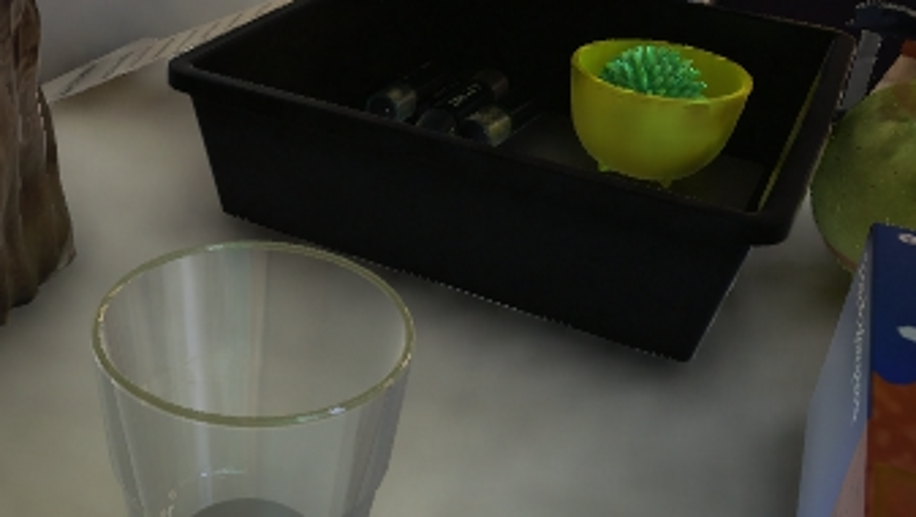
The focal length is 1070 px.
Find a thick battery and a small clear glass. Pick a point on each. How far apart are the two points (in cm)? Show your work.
Thick battery: pixel (398, 93), depth ≈ 38.7 cm
Small clear glass: pixel (197, 423), depth ≈ 14.7 cm
Gap in the image plane ≈ 8.4 cm
Depth gap = 38.7 - 14.7 = 24.0 cm
Straight-line distance = √(gap in the image plane² + depth gap²) = √(8.4² + 24.0²) = 25.4 cm
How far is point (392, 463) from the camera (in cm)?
23.4
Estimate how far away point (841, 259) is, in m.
0.303
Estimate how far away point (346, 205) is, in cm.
29.9
